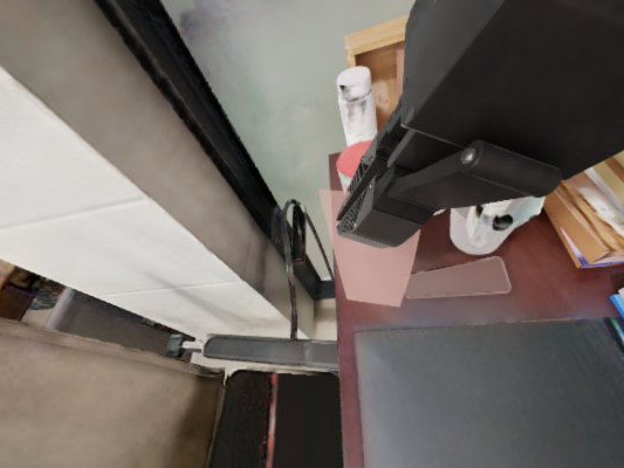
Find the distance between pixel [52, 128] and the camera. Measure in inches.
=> 11.2
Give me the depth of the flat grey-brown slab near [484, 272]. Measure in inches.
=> 14.0
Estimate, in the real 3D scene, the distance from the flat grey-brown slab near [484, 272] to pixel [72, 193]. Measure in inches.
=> 22.1
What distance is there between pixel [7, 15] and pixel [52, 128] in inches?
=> 3.9
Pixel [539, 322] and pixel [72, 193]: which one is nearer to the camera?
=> pixel [539, 322]
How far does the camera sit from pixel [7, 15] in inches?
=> 9.5
